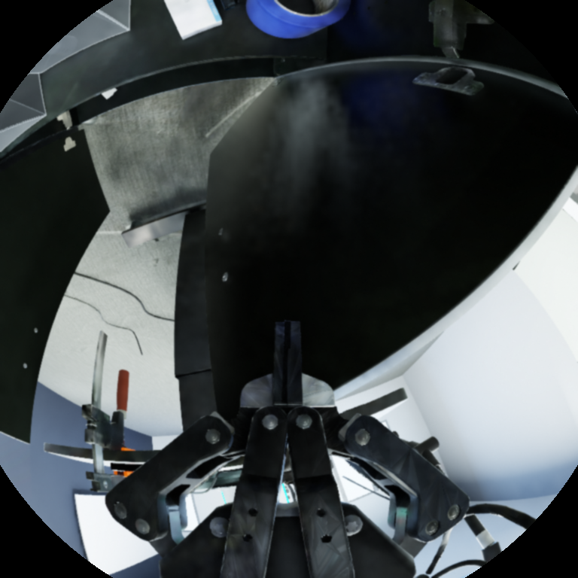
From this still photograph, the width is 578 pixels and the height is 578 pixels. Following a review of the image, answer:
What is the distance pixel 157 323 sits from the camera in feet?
3.986

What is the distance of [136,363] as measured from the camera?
145.6 cm

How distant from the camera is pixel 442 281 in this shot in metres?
0.074

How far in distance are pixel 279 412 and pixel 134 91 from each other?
0.753 meters

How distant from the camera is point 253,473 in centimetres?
5.3

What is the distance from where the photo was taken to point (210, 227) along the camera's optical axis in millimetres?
289

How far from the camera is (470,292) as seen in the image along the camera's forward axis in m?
0.065

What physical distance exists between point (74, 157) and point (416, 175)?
75.7 cm

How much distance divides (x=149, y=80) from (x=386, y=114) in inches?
25.53

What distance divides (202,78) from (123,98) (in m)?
0.225

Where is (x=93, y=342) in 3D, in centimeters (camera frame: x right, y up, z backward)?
(-131.6, -35.8, -115.6)

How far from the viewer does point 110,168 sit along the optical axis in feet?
1.891

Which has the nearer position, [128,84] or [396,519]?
[396,519]

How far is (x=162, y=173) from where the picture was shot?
0.671 m

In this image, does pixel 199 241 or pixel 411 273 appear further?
pixel 199 241

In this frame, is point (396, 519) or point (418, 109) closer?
point (396, 519)

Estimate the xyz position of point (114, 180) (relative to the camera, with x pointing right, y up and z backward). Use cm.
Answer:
(-63.3, 39.3, -61.1)
